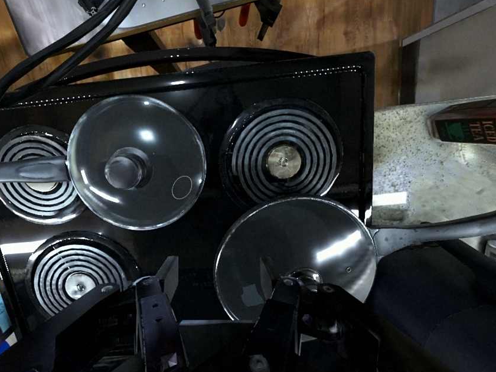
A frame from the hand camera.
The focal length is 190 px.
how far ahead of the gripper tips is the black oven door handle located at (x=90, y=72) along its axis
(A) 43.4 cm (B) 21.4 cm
B
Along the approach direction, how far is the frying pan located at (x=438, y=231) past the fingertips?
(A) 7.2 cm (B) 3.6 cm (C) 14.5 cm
C
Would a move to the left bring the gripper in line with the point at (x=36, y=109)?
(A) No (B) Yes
B
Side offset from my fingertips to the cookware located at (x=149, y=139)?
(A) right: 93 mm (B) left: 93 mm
B
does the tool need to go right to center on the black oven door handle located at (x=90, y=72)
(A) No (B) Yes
A
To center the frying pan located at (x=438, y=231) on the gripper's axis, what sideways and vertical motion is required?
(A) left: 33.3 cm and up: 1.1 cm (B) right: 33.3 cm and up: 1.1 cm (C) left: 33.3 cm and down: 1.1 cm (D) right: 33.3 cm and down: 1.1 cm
D
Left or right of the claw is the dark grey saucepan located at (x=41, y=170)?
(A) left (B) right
A
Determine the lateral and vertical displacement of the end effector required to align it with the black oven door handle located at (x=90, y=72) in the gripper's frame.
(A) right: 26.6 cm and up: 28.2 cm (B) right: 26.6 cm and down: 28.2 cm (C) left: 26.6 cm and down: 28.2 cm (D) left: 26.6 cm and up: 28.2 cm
D
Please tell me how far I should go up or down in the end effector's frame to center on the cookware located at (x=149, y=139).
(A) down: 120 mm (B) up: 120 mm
B
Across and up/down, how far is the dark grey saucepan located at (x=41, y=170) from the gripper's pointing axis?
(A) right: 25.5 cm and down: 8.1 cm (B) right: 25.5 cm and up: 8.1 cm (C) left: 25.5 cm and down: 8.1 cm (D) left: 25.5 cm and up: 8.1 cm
D
